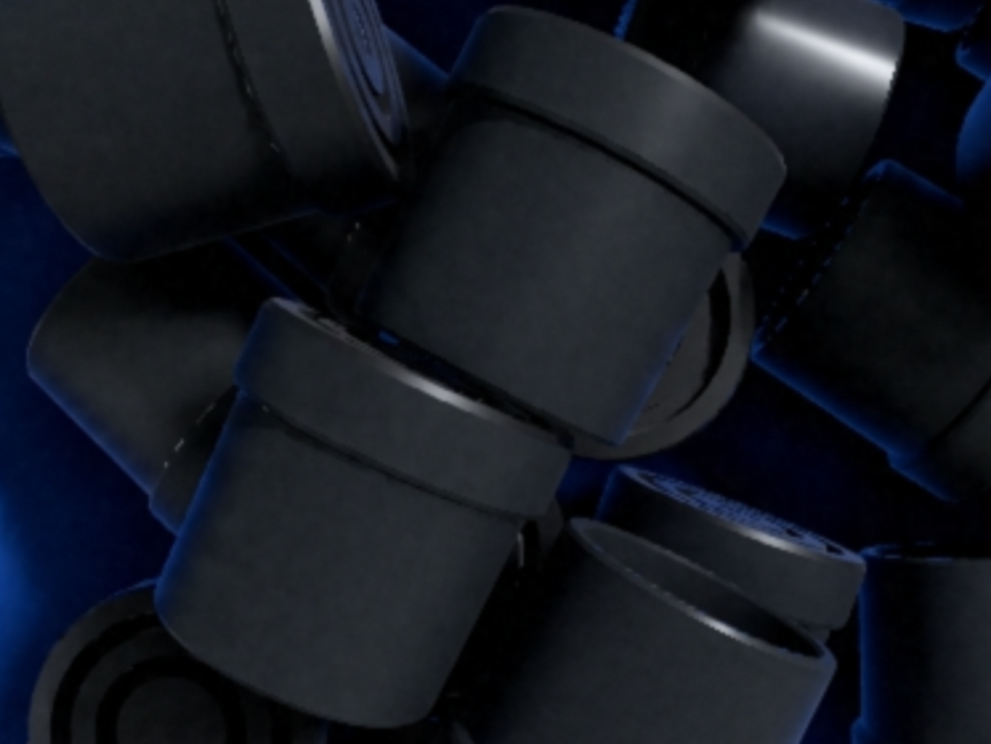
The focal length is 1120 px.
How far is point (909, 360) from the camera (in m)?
0.126
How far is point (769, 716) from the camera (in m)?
0.097
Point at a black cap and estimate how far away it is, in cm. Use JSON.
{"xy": [530, 240], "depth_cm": 9.4}
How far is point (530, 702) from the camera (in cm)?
10.1
